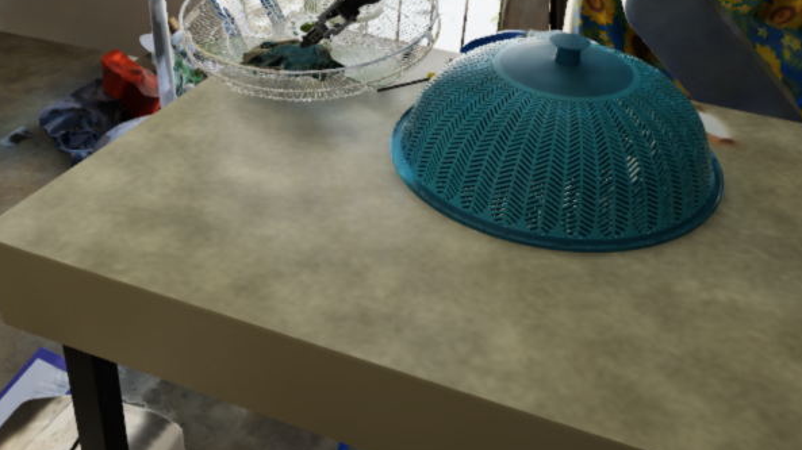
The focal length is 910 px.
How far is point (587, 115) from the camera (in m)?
1.160
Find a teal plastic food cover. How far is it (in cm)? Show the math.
Pixel: (530, 157)
Edge pixels: (391, 142), (708, 142)
Apparent span = 708 − 391 = 317 px
Physical span ≈ 43.3 cm
Depth = focal length × physical span / apparent span = 910 × 43.3 / 317 = 124.3 cm
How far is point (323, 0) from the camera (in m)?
1.603
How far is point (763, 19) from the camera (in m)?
2.101
